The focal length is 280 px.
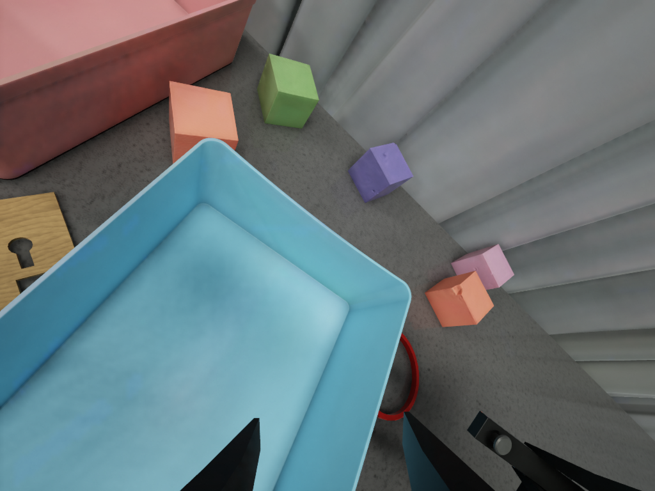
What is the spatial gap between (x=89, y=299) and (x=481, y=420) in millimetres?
302

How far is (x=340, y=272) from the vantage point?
31.9cm

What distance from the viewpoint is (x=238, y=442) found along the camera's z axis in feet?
0.210

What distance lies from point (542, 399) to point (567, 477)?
1.338ft

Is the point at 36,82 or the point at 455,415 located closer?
the point at 36,82

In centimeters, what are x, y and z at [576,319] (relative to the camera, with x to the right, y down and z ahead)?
(48.4, 14.4, 53.8)

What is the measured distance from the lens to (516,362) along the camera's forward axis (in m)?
0.505

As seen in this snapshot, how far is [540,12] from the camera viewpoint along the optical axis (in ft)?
0.966

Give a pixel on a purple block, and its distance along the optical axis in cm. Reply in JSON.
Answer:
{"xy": [390, 167], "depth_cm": 40.8}

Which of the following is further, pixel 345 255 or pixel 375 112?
pixel 375 112

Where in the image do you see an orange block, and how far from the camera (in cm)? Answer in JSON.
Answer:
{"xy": [467, 307], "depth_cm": 39.6}

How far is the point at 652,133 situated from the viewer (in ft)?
1.065

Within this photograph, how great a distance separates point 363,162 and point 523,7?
0.230 metres

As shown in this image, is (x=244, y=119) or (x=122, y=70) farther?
(x=244, y=119)

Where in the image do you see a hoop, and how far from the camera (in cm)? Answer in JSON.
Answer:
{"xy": [414, 388], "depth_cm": 37.0}

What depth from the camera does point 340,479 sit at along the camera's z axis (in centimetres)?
21.5

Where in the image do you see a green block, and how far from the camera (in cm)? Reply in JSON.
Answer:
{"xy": [284, 99], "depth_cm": 36.5}

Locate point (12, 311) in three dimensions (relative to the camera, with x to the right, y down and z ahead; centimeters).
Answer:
(-17.1, 3.6, 15.0)

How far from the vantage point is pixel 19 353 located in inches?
7.07

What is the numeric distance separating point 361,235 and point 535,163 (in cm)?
25.5

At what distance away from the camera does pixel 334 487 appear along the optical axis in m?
0.215
